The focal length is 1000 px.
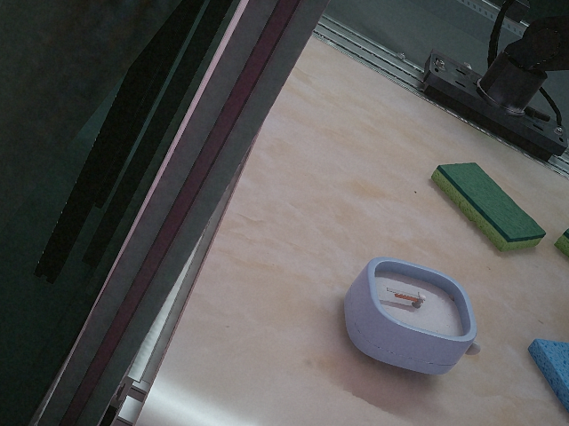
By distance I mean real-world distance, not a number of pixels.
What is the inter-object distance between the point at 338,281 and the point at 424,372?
4.35 inches

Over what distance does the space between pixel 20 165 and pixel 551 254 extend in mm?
588

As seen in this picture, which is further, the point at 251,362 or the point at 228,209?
the point at 228,209

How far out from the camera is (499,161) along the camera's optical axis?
117.9 cm

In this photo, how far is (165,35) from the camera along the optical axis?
152.5cm

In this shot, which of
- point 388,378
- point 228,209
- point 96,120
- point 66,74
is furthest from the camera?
point 96,120

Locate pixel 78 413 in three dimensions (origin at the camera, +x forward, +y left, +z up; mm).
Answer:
(563, 116, -113)

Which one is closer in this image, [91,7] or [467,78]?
[91,7]

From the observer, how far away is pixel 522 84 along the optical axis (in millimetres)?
1206

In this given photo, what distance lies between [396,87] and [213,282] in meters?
0.539

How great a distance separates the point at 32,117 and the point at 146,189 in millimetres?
1054

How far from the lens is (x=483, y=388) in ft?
2.635

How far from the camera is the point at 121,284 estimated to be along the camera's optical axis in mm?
502

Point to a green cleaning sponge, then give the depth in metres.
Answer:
[492, 208], 1.025 metres

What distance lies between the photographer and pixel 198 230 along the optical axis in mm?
478

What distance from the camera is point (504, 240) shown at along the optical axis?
99.6 cm

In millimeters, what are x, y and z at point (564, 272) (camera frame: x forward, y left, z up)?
(1034, -290, -62)

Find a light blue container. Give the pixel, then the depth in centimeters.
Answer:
(383, 327), 73.6 centimeters

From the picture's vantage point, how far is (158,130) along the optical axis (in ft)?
5.637
